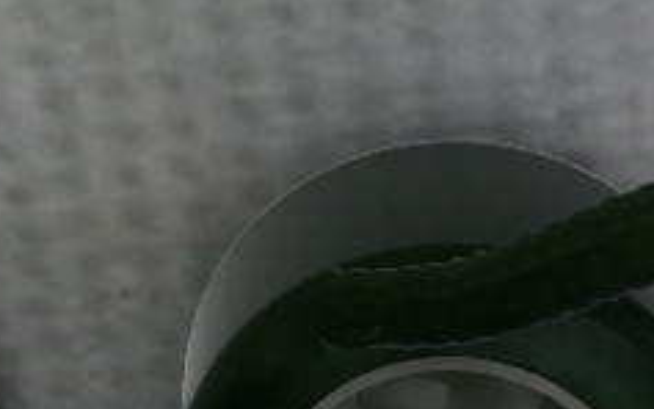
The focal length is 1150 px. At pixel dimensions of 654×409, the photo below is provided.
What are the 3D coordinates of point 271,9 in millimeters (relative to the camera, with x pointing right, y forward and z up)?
(-10, 208, 35)

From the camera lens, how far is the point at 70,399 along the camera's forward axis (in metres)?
0.23

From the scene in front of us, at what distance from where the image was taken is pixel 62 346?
23.1 centimetres

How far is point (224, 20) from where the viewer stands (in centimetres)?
20.9

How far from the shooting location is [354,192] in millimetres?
188

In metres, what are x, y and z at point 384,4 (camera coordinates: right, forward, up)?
(0.010, 0.206, 0.035)

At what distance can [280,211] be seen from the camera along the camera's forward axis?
19.9 centimetres

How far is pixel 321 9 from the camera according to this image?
0.21 meters

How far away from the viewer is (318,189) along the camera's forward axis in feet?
0.64

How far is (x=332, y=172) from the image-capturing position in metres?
0.20

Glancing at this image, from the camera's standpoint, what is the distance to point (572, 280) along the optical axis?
0.473 feet

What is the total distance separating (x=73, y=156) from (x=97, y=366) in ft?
0.14

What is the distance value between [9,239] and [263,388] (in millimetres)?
80

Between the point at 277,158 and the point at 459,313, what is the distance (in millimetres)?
73

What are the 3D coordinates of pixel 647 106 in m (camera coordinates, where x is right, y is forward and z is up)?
(0.056, 0.207, 0.017)
